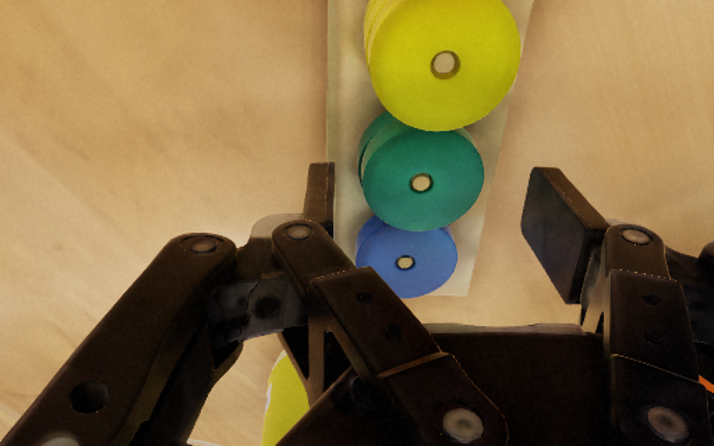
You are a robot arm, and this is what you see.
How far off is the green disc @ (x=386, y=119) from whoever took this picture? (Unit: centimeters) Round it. 17
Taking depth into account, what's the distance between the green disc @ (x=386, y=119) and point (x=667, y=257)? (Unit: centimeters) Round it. 9
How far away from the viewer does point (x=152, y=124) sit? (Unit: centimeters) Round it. 19
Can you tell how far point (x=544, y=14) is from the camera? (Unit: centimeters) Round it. 17
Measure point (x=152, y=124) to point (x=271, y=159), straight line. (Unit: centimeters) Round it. 4
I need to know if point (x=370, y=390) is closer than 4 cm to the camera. No
